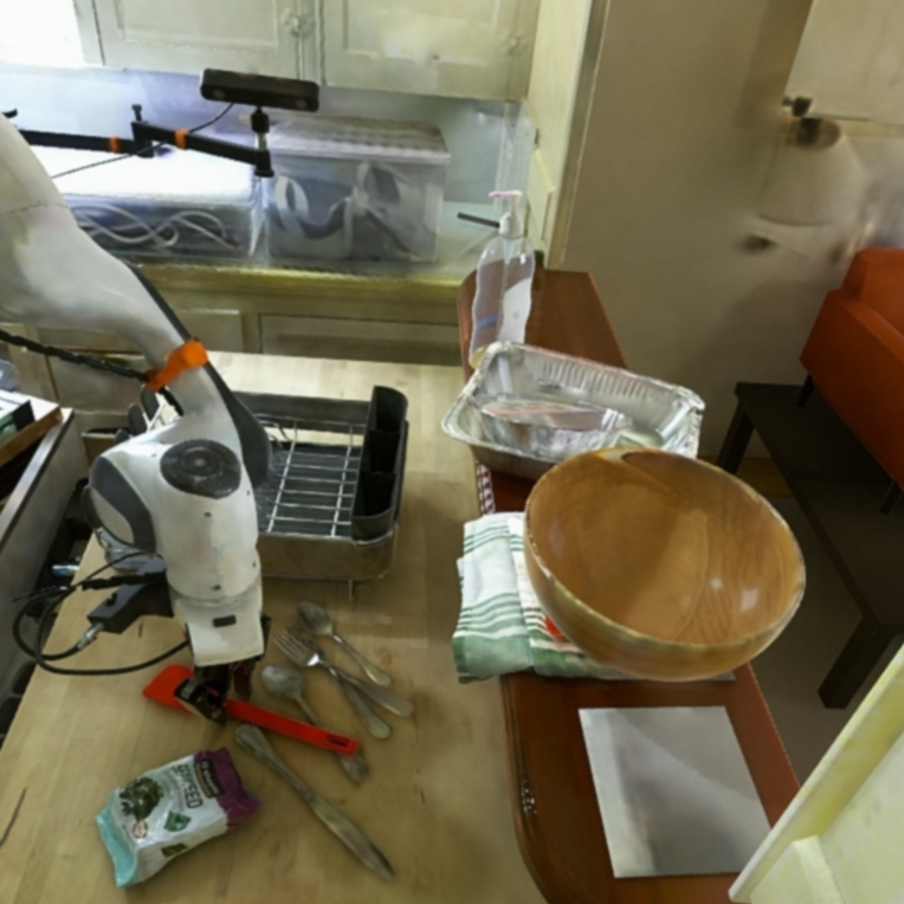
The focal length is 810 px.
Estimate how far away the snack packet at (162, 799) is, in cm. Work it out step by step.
Actual size ≈ 8.8 cm
Edges: (147, 772), (191, 848)
Size in the image = √((191 - 147)² + (848 - 772)²) = 88 px
Depth = focal length × actual size / size in the image = 810 × 8.8 / 88 = 81.0 cm
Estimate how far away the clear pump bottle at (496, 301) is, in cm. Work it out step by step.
Actual size ≈ 8.7 cm
Edges: (474, 299), (530, 306)
Size in the image = √((530 - 474)² + (306 - 299)²) = 56 px
Depth = focal length × actual size / size in the image = 810 × 8.7 / 56 = 125.8 cm
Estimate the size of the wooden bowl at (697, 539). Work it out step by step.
Actual size ≈ 27.4 cm
Edges: (527, 499), (784, 627)
Size in the image = √((784 - 527)² + (627 - 499)²) = 287 px
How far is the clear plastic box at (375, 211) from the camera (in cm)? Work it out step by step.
Actual size ≈ 39.4 cm
Edges: (263, 204), (439, 215)
Size in the image = √((439 - 263)² + (215 - 204)²) = 176 px
Depth = focal length × actual size / size in the image = 810 × 39.4 / 176 = 181.3 cm
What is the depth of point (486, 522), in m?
1.001
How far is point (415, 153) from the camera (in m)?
1.799
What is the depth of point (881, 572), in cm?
207.8
